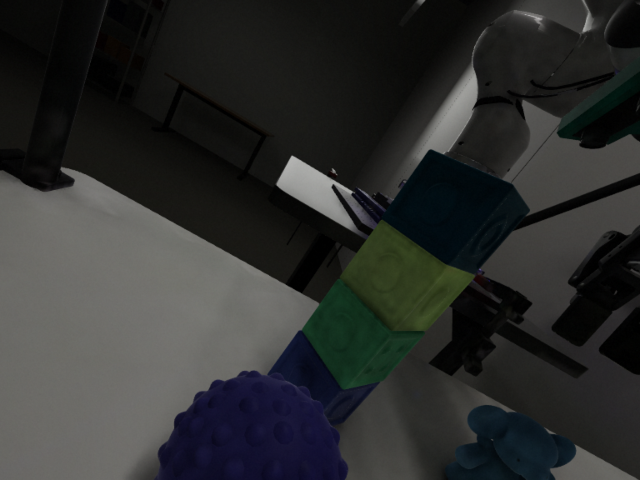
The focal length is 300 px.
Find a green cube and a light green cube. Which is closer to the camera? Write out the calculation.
Green cube: at (347, 332), depth ≈ 20.8 cm
Light green cube: at (407, 300), depth ≈ 18.6 cm
Comparison: 18.6 < 20.8
Closer: light green cube
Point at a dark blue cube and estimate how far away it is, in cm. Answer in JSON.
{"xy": [459, 228], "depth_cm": 17.3}
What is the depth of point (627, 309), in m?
0.804
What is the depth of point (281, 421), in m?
0.120
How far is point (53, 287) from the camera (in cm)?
22.1
